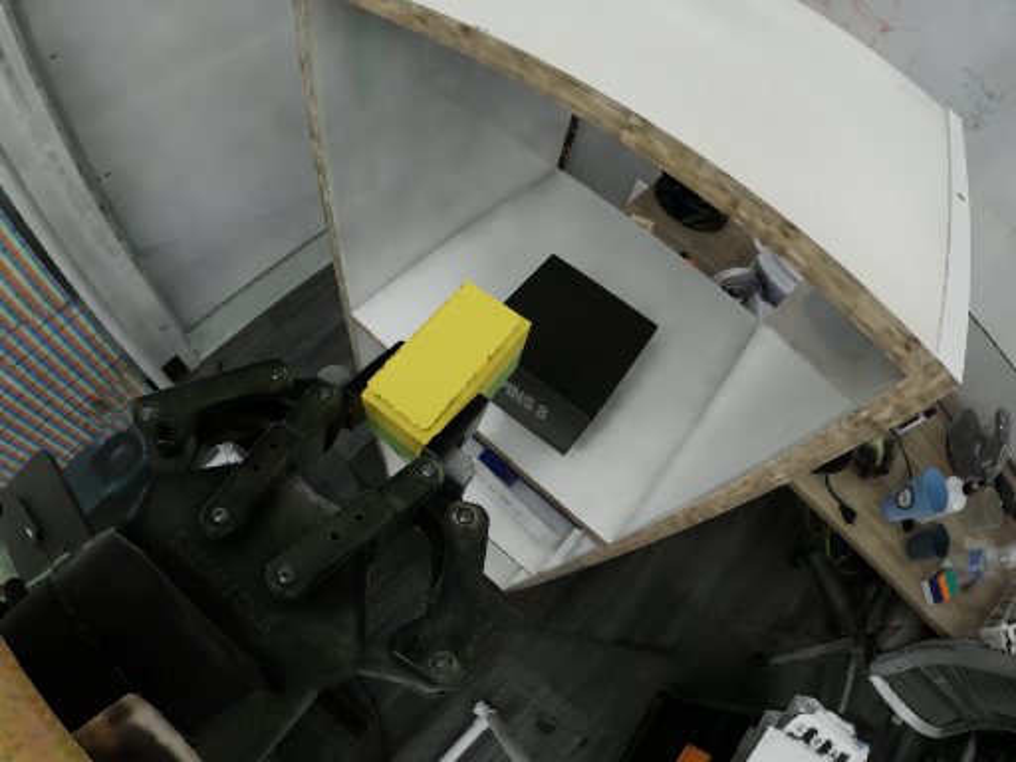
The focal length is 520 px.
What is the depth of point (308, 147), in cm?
145.1
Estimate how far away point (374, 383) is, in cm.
17.5
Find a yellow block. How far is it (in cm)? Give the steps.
Location: (473, 350)
Opposite edges: (384, 428), (506, 305)
Apparent size = √((506 - 384)² + (428 - 305)²) = 173 px
Real size ≈ 6.5 cm
Depth = focal length × real size / apparent size = 520 × 6.5 / 173 = 19.5 cm
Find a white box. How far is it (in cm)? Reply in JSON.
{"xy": [546, 518], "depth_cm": 60.6}
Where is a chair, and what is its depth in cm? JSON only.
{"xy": [903, 675], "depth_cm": 81.3}
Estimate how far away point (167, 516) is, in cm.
12.2
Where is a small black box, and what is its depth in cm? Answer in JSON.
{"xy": [556, 431], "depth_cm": 37.7}
